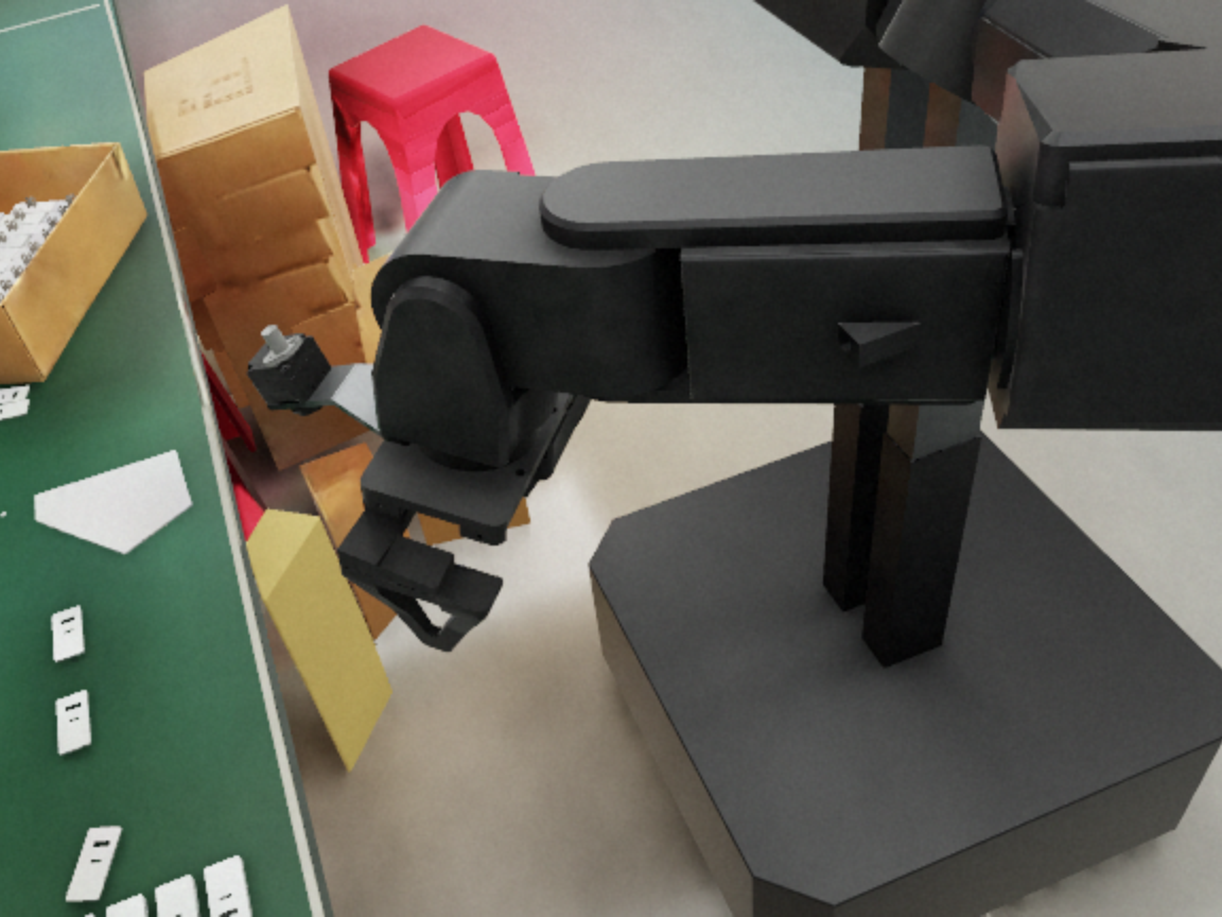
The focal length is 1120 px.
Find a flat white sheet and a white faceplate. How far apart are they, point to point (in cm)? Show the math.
Flat white sheet: pixel (134, 504), depth ≈ 99.5 cm
White faceplate: pixel (88, 881), depth ≈ 73.4 cm
Gap in the image plane ≈ 24.6 cm
Depth gap = 99.5 − 73.4 = 26.1 cm
Total distance = √(gap in the image plane² + depth gap²) = √(24.6² + 26.1²) = 35.9 cm
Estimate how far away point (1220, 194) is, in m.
0.307
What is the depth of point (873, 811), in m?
1.221
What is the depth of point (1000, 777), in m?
1.229
